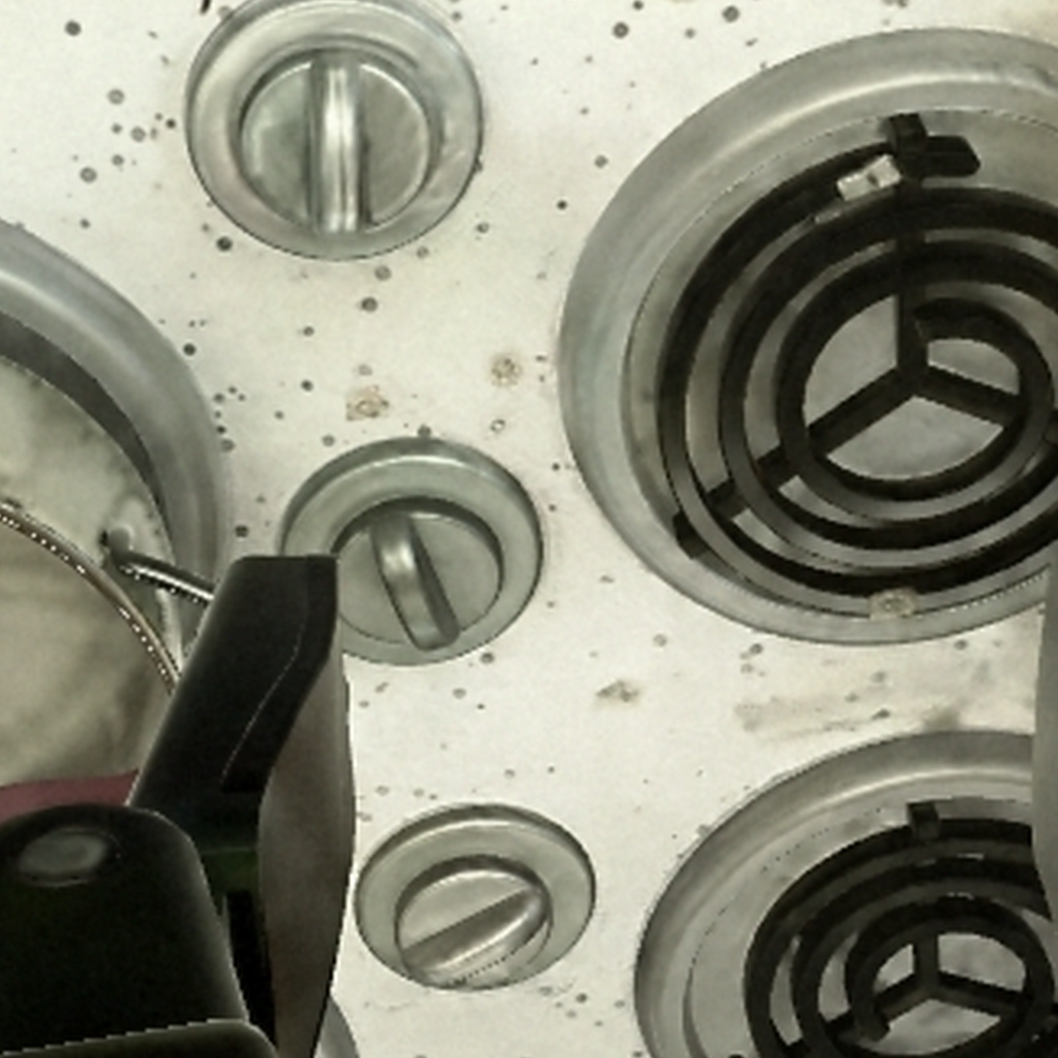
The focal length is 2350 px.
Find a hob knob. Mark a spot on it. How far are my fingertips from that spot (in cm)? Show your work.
Where the fingertips would meet: at (698, 666), depth ≈ 15.5 cm
Hob knob: at (493, 904), depth ≈ 51.6 cm
Forward = object depth − fingertip depth = 51.6 − 15.5 = 36.1 cm
Right of the fingertips ≈ -3.4 cm
Down from the fingertips ≈ 8.4 cm
Straight-line distance = √(forward² + right² + down²) = √(36.1² + (-3.4)² + 8.4²) = 37.2 cm
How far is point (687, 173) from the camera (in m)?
0.427
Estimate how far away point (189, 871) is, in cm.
10.5
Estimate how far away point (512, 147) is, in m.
0.432
